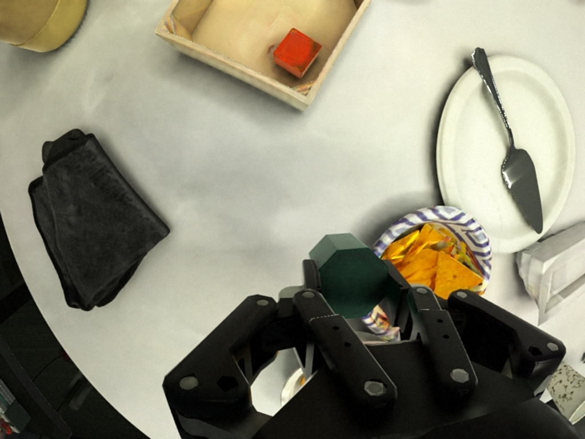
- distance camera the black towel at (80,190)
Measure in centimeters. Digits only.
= 23.0
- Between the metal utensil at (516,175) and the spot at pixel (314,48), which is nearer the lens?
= spot at pixel (314,48)
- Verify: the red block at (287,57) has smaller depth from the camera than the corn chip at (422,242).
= Yes
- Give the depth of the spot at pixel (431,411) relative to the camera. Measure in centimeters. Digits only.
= 6.1
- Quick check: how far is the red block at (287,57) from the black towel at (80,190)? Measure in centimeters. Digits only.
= 21.5
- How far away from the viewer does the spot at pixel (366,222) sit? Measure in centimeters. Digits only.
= 28.8
